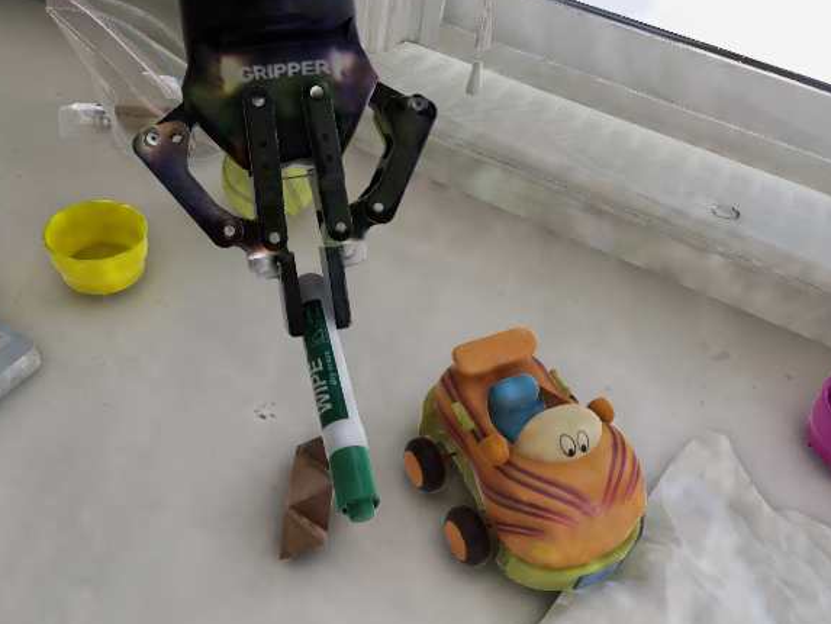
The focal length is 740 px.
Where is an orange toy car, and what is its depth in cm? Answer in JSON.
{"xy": [544, 475], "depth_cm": 32.3}
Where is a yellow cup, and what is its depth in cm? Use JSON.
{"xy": [115, 245], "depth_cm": 47.6}
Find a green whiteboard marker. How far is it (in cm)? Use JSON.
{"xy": [316, 349], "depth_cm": 32.4}
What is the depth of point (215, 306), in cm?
45.5
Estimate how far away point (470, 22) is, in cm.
54.4
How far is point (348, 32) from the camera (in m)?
0.31
